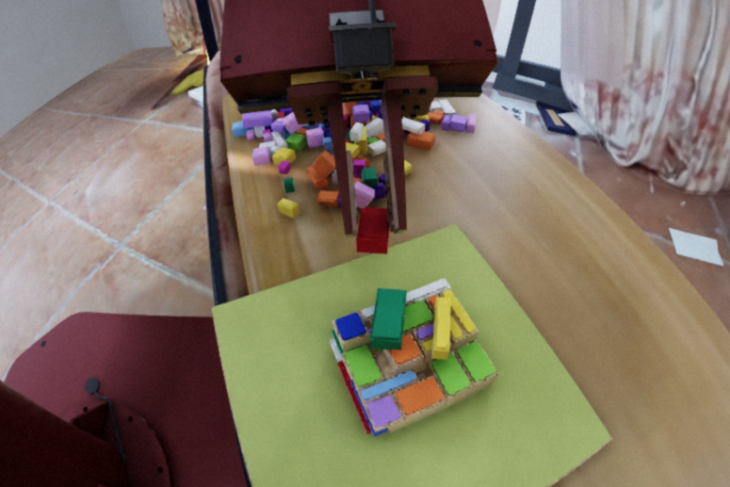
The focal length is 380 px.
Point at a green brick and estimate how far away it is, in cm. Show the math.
Position in the image: (394, 314)
Edges: (385, 349), (391, 289)
Apparent size = sqrt((391 - 385)^2 + (349 - 289)^2) = 60 px
Physical size: about 3.2 cm
Depth = focal length * physical size / apparent size = 380 * 3.2 / 60 = 20.3 cm
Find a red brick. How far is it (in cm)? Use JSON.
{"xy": [367, 234], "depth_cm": 18.8}
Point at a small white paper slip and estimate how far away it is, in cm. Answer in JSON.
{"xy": [706, 247], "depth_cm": 79.9}
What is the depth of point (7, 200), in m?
1.28
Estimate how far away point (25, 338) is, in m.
0.76
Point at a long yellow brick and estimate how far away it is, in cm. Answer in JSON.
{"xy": [441, 336], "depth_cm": 17.6}
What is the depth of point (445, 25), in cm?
17.1
